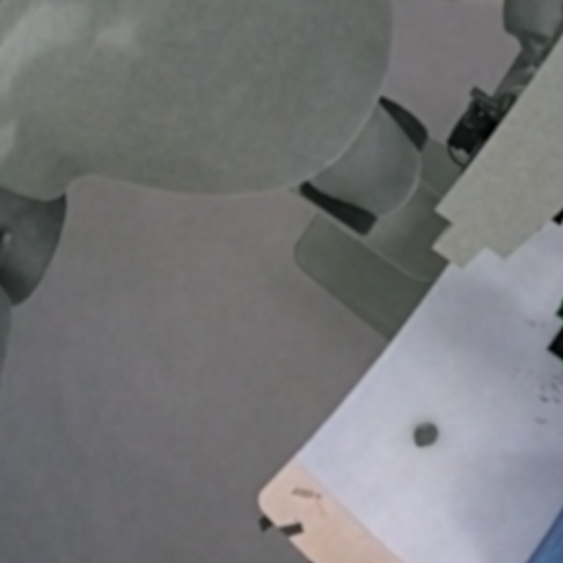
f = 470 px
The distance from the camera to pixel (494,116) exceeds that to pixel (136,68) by 79 millimeters.
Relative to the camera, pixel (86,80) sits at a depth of 196 millimeters.
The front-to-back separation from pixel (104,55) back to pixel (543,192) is 33 millimeters.
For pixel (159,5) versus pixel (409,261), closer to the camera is pixel (159,5).
